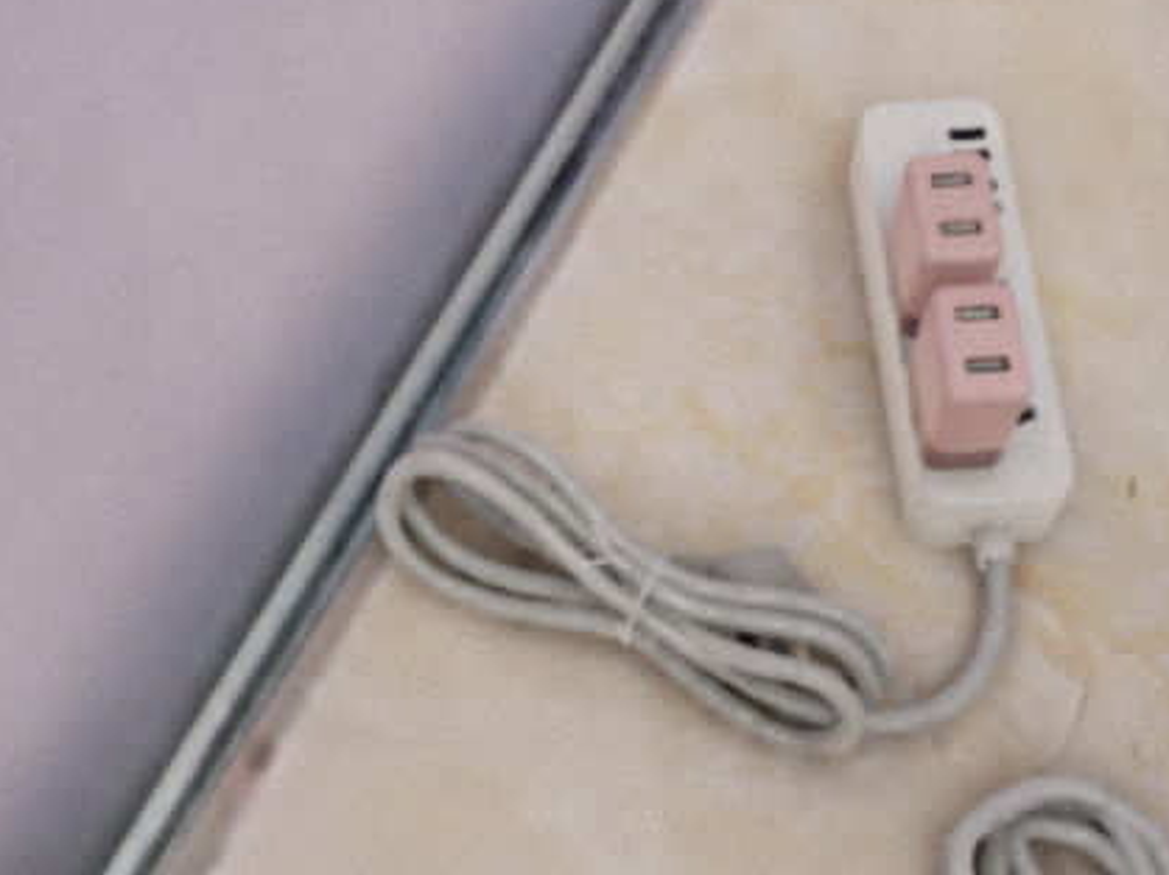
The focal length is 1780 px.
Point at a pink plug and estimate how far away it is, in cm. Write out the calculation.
Position in the image: (946, 370)
Opposite edges: (962, 285), (975, 469)
Size in the image = sqrt((975 - 962)**2 + (469 - 285)**2) = 184 px
Actual size ~ 5.8 cm
Distance = focal length * actual size / size in the image = 1780 * 5.8 / 184 = 56.1 cm
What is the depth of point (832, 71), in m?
0.670
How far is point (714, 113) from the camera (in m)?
0.662
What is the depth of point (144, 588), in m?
0.560
